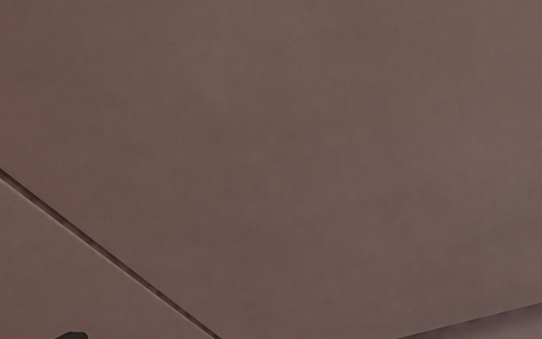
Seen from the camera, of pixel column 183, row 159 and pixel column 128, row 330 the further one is pixel column 128, row 330.
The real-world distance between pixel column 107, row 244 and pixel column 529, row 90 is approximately 27.9 centimetres.
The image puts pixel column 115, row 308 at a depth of 49.2 centimetres.
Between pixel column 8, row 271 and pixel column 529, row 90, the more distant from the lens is pixel column 8, row 271.
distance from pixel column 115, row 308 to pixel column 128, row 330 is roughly 5.0 centimetres
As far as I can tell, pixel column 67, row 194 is 35.4 centimetres from the camera.
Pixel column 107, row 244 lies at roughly 40.6 centimetres from the camera.
